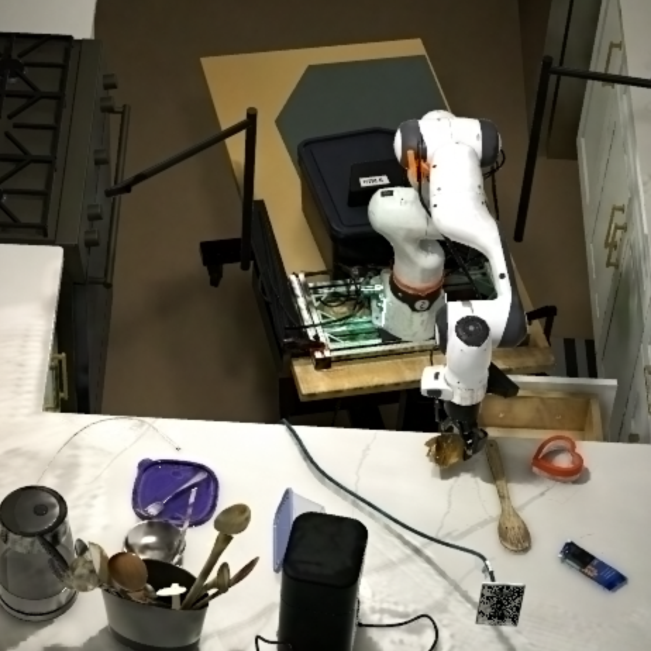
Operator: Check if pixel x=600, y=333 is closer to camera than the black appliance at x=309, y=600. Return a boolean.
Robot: false
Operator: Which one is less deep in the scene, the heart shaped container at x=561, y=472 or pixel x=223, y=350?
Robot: the heart shaped container at x=561, y=472
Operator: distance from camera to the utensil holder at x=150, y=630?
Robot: 3.97 meters
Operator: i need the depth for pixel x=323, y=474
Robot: 4.34 meters
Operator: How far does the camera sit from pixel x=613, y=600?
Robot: 4.19 meters
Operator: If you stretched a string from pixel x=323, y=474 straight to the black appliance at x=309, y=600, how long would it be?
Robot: 0.49 meters
